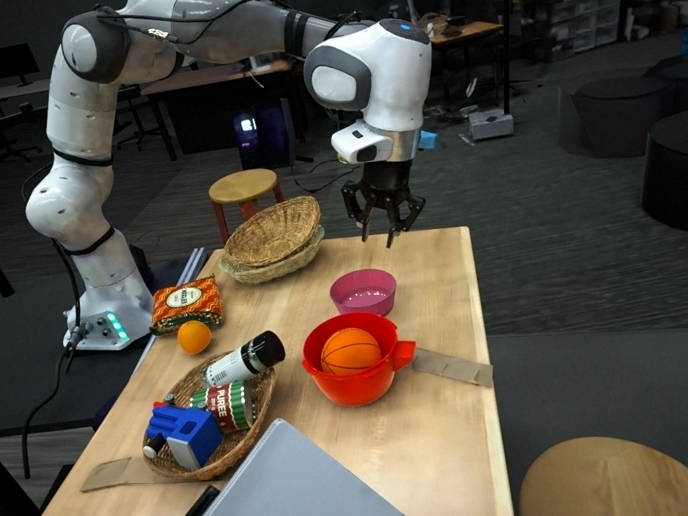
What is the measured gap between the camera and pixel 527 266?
2690 millimetres

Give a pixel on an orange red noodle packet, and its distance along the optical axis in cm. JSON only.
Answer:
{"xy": [195, 296], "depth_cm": 100.9}

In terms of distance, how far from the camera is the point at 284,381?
82.0 cm

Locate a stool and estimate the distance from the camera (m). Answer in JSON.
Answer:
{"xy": [259, 183], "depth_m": 2.463}

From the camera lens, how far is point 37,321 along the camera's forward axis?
134.6 cm

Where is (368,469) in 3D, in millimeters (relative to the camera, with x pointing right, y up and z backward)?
(31, -265, -657)

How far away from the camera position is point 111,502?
2.237 feet

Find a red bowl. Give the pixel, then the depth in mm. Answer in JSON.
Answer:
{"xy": [358, 387], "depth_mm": 707}

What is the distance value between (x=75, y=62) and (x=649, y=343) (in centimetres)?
217.6

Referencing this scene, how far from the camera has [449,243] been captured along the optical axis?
3.581ft

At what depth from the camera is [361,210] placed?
0.887m

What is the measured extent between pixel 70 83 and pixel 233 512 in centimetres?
82.1

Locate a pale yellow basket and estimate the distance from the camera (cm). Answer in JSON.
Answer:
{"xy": [274, 270], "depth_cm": 104.8}

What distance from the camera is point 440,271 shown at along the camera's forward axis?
39.75 inches

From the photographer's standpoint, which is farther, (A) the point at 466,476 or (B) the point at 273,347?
(B) the point at 273,347

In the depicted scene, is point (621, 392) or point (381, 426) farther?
point (621, 392)

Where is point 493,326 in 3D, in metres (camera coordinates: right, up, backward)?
(0.668, -0.308, -2.345)

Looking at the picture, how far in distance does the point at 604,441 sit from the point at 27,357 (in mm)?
1256

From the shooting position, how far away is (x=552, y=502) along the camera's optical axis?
2.995ft

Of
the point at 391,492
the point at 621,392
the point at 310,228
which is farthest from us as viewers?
the point at 621,392

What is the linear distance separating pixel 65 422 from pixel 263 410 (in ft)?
1.818
